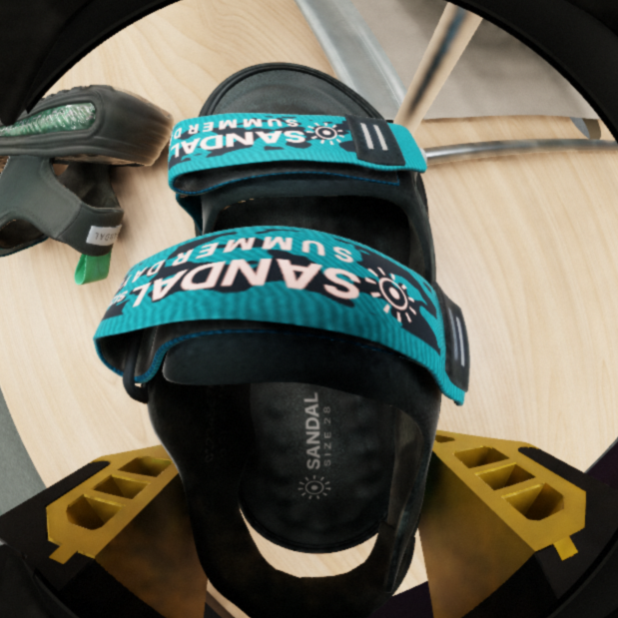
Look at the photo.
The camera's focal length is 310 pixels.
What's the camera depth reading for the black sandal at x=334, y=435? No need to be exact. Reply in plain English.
4 inches.
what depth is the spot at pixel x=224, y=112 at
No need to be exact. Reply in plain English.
Its depth is about 4 inches.
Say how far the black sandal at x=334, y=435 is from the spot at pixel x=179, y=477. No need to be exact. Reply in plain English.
Approximately 2 inches.
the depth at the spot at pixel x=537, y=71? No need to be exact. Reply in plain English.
Estimated at 6 inches.
